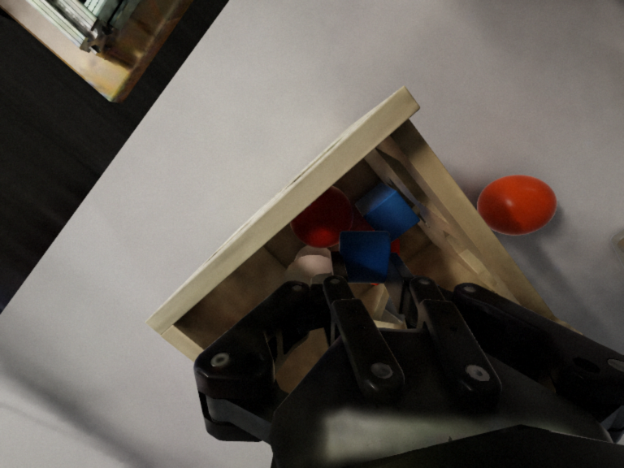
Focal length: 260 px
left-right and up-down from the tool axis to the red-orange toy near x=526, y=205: Right by 12.9 cm, then up by 3.3 cm.
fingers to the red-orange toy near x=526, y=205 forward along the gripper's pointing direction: 4.0 cm.
